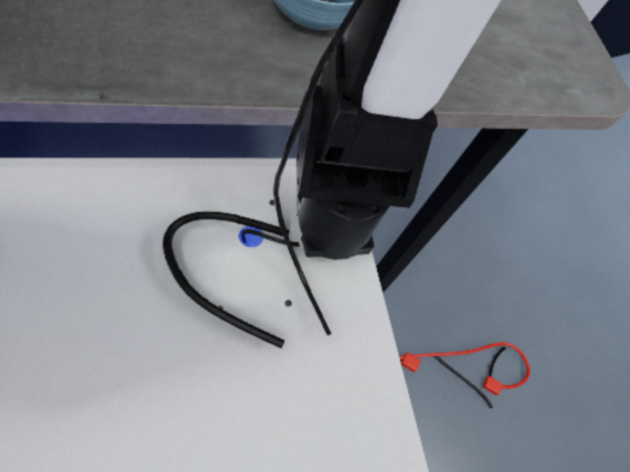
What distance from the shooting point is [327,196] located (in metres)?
0.337

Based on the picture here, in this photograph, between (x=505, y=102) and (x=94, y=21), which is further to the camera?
(x=505, y=102)

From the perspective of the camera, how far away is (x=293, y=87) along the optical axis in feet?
1.633

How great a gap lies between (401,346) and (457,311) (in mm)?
189

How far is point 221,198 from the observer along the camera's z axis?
415mm

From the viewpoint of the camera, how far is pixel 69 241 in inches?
14.58

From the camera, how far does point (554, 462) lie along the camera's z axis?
45.46 inches

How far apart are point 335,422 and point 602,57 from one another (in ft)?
1.957

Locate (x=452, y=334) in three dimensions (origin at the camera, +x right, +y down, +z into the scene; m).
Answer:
(0.344, 0.245, 1.253)

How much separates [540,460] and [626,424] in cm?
28.2

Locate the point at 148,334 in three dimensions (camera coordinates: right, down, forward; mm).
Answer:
(-111, 66, 349)

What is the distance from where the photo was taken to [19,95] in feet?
1.399

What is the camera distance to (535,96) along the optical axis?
57.5 centimetres

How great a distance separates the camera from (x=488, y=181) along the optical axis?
1522mm

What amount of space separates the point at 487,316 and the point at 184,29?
1.066 meters

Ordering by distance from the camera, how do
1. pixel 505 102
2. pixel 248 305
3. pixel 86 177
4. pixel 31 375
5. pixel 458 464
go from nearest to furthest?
pixel 31 375, pixel 248 305, pixel 86 177, pixel 505 102, pixel 458 464

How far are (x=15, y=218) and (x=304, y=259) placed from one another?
0.208 metres

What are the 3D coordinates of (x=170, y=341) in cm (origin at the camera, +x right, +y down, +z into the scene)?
(-9.7, 7.1, 34.9)

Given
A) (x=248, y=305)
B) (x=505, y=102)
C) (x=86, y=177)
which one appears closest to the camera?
(x=248, y=305)

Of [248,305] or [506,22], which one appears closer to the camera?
[248,305]

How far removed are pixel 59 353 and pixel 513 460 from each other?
110.3 cm

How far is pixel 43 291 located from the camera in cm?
34.9

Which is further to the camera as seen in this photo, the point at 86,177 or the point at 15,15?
the point at 15,15
